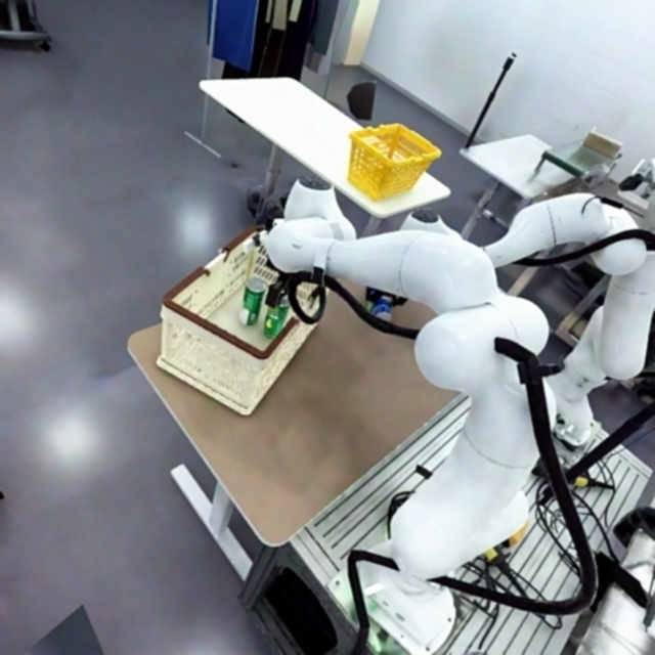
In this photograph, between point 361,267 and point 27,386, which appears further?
point 27,386

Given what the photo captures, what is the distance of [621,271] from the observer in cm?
103.4

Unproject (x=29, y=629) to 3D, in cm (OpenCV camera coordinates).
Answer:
(-89.7, 90.9, 136.3)

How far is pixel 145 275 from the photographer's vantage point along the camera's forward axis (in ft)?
8.093

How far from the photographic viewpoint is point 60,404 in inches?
73.03

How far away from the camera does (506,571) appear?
3.425 feet

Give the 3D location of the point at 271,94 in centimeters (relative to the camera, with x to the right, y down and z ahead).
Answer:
(-28.8, -120.3, 234.3)

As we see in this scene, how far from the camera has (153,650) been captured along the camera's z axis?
4.627ft

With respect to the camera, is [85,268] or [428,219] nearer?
[428,219]

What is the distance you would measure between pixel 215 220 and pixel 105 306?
3.281 feet

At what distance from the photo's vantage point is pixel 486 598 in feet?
2.510

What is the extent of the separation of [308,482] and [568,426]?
2.926 feet

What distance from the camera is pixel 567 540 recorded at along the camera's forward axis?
1.195m

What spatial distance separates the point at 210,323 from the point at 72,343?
1.477 m

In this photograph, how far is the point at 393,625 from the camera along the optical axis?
3.042 ft

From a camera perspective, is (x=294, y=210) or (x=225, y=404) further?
(x=225, y=404)

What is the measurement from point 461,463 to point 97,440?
5.253 feet
